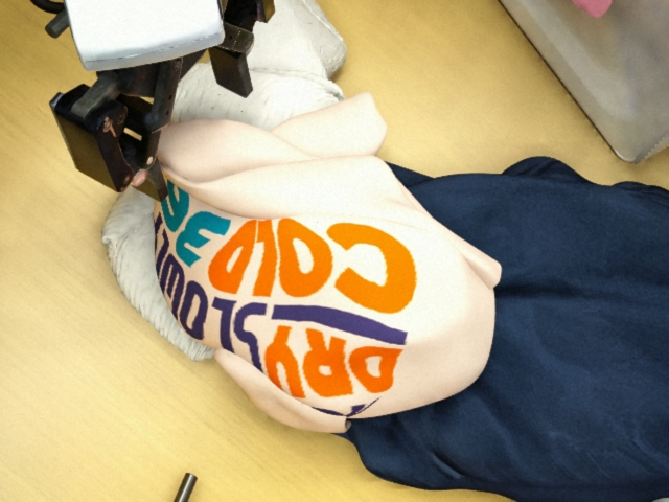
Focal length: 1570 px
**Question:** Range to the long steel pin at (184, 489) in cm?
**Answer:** 90.9

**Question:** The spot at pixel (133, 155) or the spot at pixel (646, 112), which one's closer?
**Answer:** spot at pixel (133, 155)

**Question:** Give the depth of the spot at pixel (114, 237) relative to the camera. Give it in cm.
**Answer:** 93.7

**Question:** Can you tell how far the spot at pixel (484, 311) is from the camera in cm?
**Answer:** 87.3

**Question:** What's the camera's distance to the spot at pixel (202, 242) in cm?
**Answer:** 88.3

